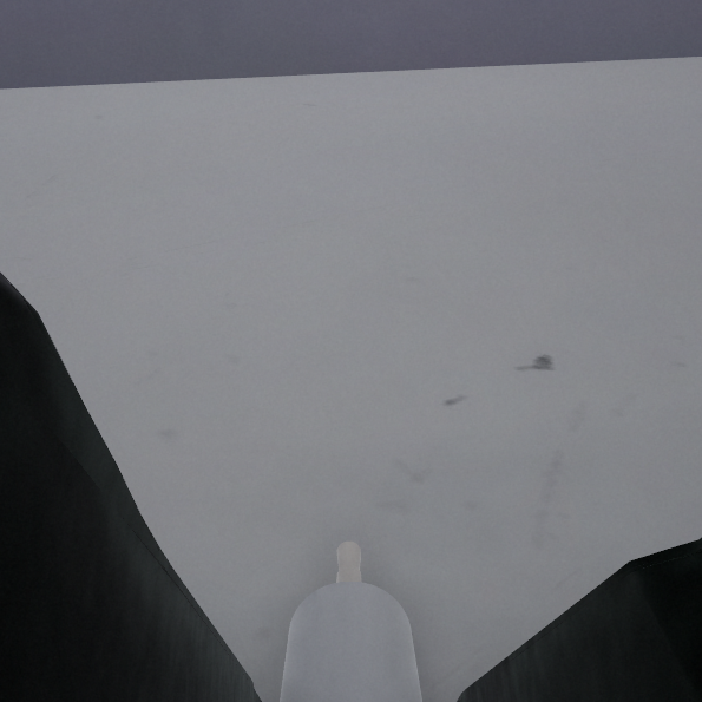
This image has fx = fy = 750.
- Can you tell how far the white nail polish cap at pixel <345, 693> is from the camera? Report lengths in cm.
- The depth is 7.1 centimeters.
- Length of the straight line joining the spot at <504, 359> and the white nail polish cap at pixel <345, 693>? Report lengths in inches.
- 5.4 inches or so.
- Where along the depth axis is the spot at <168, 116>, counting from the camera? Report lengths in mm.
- Roughly 366 millimeters from the viewpoint.
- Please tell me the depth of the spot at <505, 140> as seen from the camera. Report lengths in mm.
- 336 millimeters.
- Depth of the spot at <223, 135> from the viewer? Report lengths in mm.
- I'd say 344 millimeters.
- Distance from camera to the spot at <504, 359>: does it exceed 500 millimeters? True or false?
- False.
